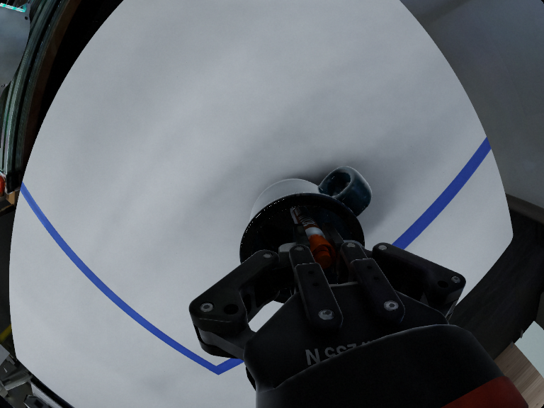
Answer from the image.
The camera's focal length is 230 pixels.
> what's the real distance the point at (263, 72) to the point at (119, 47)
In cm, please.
19.1
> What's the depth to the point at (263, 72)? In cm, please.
22.2
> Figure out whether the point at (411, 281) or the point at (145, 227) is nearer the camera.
point at (411, 281)
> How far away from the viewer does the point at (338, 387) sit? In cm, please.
3.4
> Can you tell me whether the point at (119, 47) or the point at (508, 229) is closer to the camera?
point at (119, 47)
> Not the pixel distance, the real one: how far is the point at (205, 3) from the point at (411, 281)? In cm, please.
32.8
